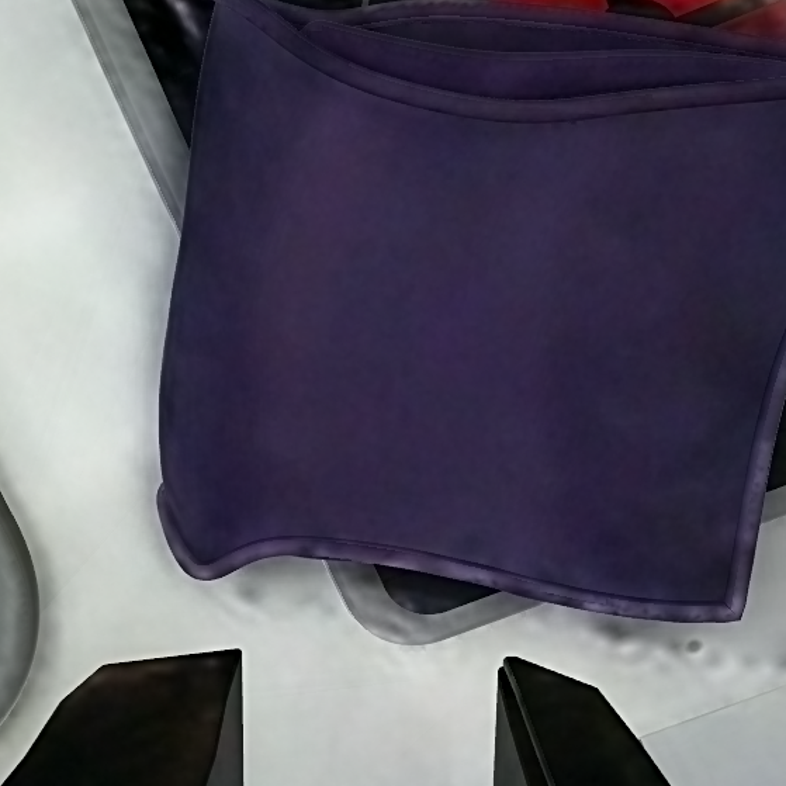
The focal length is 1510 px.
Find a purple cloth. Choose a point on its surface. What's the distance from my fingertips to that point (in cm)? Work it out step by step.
Where the fingertips would meet: at (360, 748), depth: about 16.2 cm
Purple cloth: at (491, 208), depth: about 23.7 cm
Ahead = object depth - fingertip depth = 23.7 - 16.2 = 7.5 cm
Right of the fingertips: about 2.4 cm
Down from the fingertips: about -6.2 cm
Distance = sqrt(ahead^2 + right^2 + down^2) = sqrt(7.5^2 + 2.4^2 + (-6.2)^2) = 10.0 cm
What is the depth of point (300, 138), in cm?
23.2
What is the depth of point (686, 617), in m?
0.250
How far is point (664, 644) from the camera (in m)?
0.282
